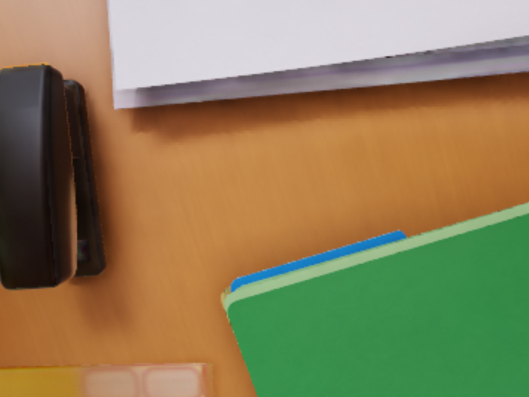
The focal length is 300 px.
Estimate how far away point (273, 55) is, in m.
0.16
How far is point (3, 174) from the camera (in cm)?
14.9
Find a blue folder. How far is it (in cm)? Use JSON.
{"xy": [282, 268], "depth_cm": 16.6}
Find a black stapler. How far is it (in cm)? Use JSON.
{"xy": [37, 230], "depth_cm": 14.7}
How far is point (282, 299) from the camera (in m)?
0.17
